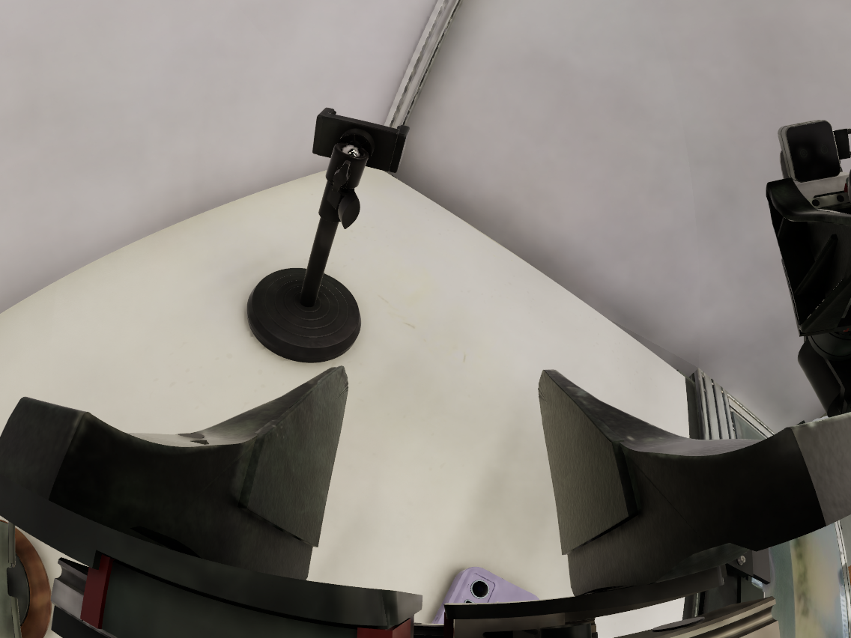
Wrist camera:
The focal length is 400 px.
Quick check: fingertips to the black phone stand at (309,323), along the approach axis, how far?
[a] 3 inches [b] 6 inches
[b] 6 inches
What is the distance between the camera and the spot at pixel (156,204)?
[a] 14 inches [b] 50 inches [c] 26 inches [d] 97 inches
[a] 14 inches
Determine the left-right offset of the black phone stand at (309,323) from the fingertips.
[a] 5 inches left [b] 5 inches right
[a] 5 inches left
Need the left-right offset of the spot at pixel (794,305) wrt the fingertips.
[a] 8 inches right [b] 8 inches left
[a] 8 inches right
What lateral offset separates the spot at pixel (156,204) from the gripper's fingertips?
[a] 12 inches left [b] 12 inches right
[a] 12 inches left
